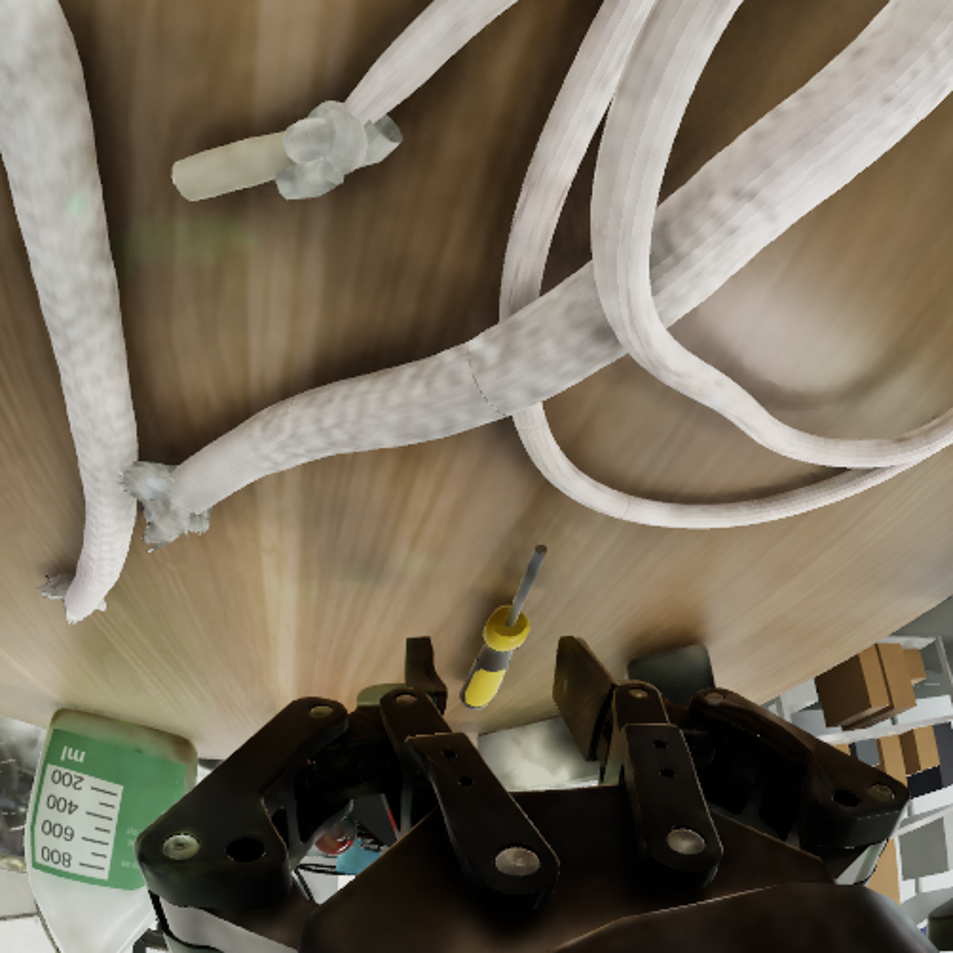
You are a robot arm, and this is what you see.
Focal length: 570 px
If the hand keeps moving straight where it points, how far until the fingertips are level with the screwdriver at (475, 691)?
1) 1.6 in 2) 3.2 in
1
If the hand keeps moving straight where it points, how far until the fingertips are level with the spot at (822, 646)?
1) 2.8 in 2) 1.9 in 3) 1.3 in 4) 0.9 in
2
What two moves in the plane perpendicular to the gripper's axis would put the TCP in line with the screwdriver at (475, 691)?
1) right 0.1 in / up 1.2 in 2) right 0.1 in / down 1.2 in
2
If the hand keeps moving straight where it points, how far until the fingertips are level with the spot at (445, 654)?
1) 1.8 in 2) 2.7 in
1
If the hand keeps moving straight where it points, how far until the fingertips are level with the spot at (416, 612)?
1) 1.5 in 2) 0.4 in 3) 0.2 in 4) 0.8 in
4
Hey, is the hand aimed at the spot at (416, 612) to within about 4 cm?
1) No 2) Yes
2
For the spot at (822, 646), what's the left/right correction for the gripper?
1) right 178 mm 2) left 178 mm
1
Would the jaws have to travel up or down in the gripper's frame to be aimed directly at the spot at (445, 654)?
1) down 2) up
1
